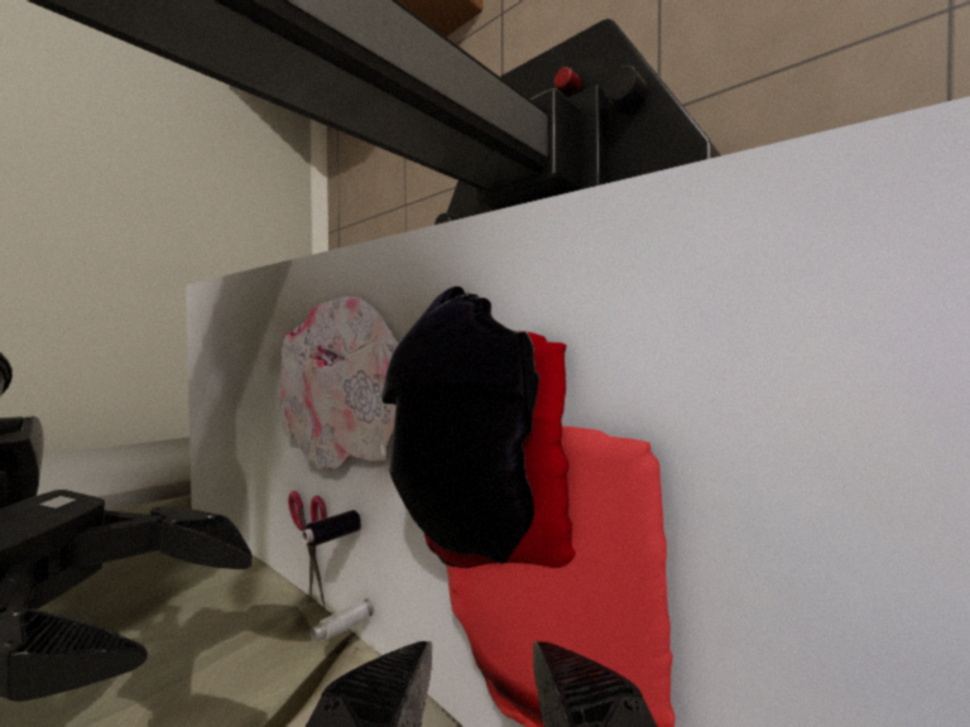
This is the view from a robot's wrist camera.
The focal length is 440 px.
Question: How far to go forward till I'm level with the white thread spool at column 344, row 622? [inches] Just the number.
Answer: 10.5

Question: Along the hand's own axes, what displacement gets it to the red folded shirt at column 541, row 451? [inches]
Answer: 1.4 to the right, 2.9 up, 3.3 forward

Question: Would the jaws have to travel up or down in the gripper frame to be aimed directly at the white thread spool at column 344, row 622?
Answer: down

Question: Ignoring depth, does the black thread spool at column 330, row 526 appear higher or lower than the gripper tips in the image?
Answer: higher

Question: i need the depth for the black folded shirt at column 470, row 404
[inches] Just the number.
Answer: 11.1

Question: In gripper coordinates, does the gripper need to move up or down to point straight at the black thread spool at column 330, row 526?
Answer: down

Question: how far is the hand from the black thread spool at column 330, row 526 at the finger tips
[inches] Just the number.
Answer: 12.2

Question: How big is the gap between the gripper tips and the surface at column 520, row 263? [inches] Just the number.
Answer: 9.6

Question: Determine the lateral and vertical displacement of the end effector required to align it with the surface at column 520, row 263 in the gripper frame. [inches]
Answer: 1.1 to the right, 8.2 up

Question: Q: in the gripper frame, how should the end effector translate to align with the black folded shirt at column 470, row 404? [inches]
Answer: 0.3 to the left, 4.0 up

